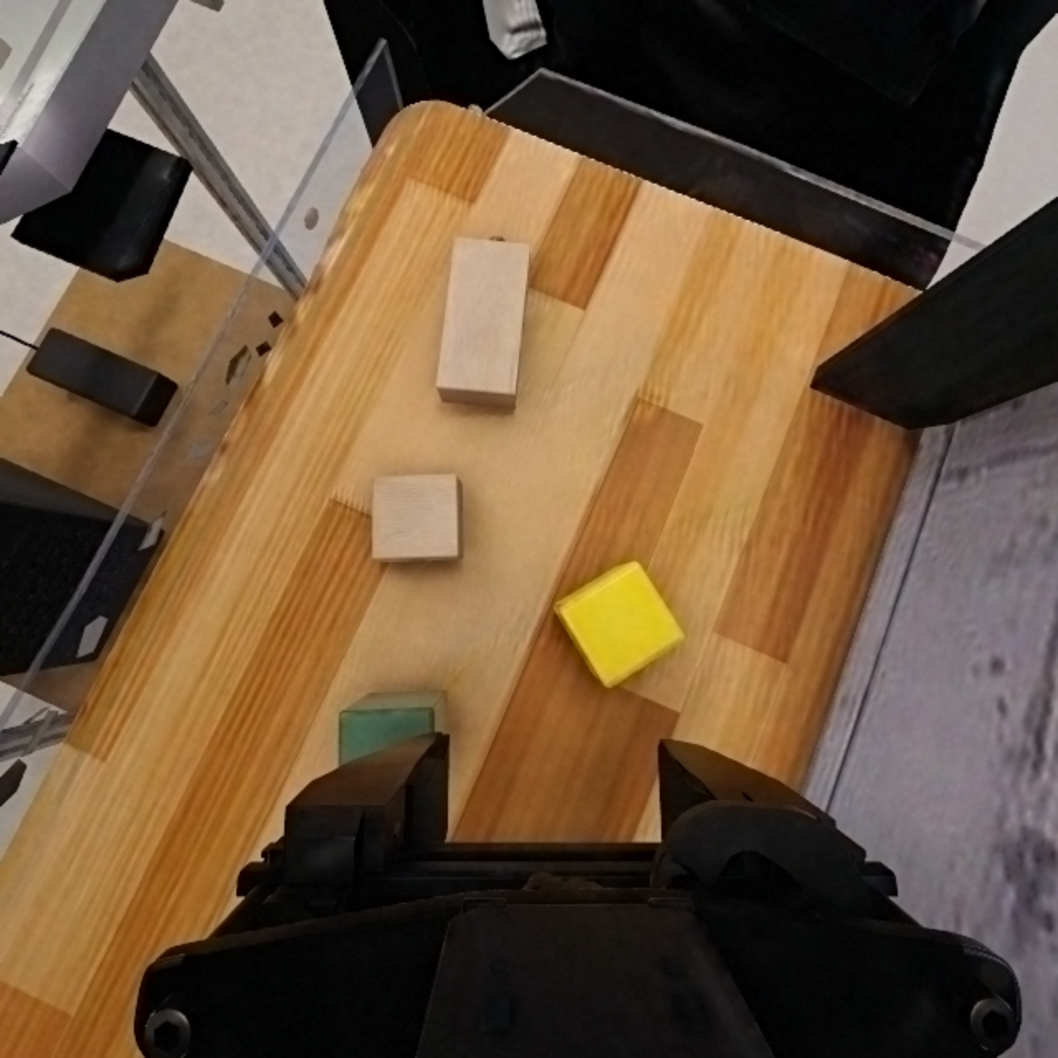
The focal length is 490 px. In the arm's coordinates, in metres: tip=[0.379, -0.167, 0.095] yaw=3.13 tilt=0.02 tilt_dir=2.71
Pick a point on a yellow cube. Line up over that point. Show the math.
Yellow cube: at (614, 609)
Spot straight below the gripper: (543, 721)
Gap right in the picture ~ 0.022 m
Gap up in the picture ~ 0.041 m
Picture right, in the arm's axes = (cos(yaw), sin(yaw)) = (cos(3.13), sin(3.13)) = (-1.000, 0.012)
Picture up, in the arm's axes = (-sin(yaw), cos(yaw)) = (-0.012, -1.000)
Move = gap right * picture right + gap up * picture up = 0.022 * (-1.000, 0.012) + 0.041 * (-0.012, -1.000) = (-0.022, -0.041) m
Goal = tip + move = (0.379, -0.167) + (-0.022, -0.041) = (0.357, -0.208) m
Distance to move = sqrt((-0.022)**2 + (-0.041)**2) = 0.047 m
Lined up before the move (within 0.02 m)? 0.047 >= 0.02, so no
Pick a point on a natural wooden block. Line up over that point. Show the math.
Natural wooden block: at (412, 508)
Spot straight below the gripper: (543, 721)
Gap right in the picture ~ -0.046 m
Gap up in the picture ~ 0.075 m
Picture right, in the arm's axes = (cos(yaw), sin(yaw)) = (cos(3.13), sin(3.13)) = (-1.000, 0.012)
Picture up, in the arm's axes = (-sin(yaw), cos(yaw)) = (-0.012, -1.000)
Move = gap right * picture right + gap up * picture up = -0.046 * (-1.000, 0.012) + 0.075 * (-0.012, -1.000) = (0.045, -0.076) m
Goal = tip + move = (0.379, -0.167) + (0.045, -0.076) = (0.424, -0.243) m
Distance to move = sqrt(0.045**2 + (-0.076)**2) = 0.088 m
Lined up before the move (within 0.02 m)? 0.088 >= 0.02, so no
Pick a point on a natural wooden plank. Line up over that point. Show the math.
Natural wooden plank: at (473, 290)
Spot straight below the gripper: (543, 721)
Gap right in the picture ~ -0.026 m
Gap up in the picture ~ 0.158 m
Picture right, in the arm's axes = (cos(yaw), sin(yaw)) = (cos(3.13), sin(3.13)) = (-1.000, 0.012)
Picture up, in the arm's axes = (-sin(yaw), cos(yaw)) = (-0.012, -1.000)
Move = gap right * picture right + gap up * picture up = -0.026 * (-1.000, 0.012) + 0.158 * (-0.012, -1.000) = (0.024, -0.158) m
Goal = tip + move = (0.379, -0.167) + (0.024, -0.158) = (0.403, -0.325) m
Distance to move = sqrt(0.024**2 + (-0.158)**2) = 0.160 m
Lined up before the move (within 0.02 m)? 0.160 >= 0.02, so no
